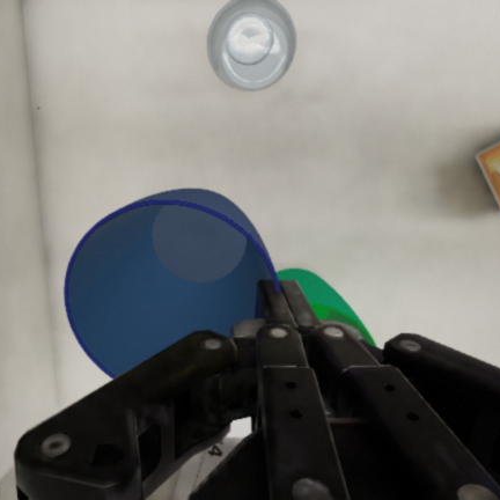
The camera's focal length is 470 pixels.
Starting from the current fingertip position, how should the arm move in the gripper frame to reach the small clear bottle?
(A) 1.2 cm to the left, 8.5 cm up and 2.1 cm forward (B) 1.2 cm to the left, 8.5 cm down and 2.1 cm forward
A
